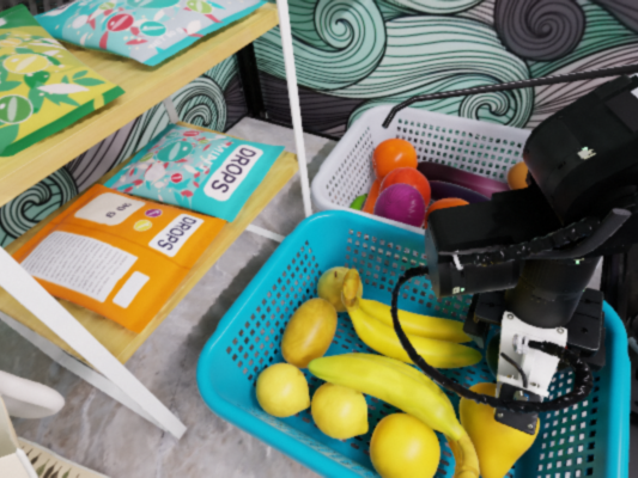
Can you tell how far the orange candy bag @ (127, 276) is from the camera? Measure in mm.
345 mm.
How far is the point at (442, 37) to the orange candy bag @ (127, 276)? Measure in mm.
588 mm.
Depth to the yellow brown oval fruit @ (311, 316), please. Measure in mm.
451 mm.
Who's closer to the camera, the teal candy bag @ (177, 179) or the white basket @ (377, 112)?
The teal candy bag.
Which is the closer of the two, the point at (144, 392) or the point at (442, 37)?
The point at (144, 392).
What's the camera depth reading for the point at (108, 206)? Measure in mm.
402 mm.
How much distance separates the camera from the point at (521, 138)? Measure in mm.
590 mm.
